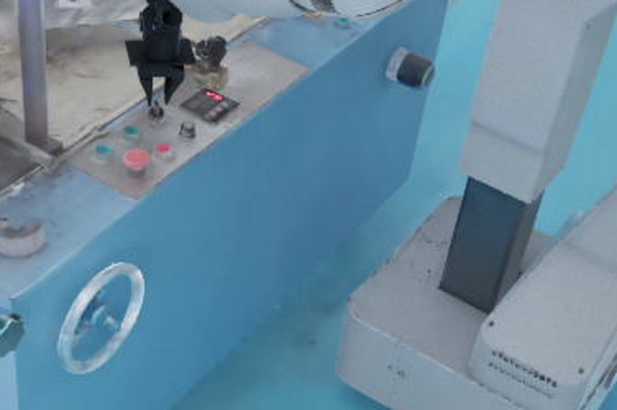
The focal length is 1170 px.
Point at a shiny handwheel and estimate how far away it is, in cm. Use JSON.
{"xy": [91, 305], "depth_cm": 173.8}
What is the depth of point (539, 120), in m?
2.023
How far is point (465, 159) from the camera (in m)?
2.172
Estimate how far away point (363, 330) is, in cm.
232.1
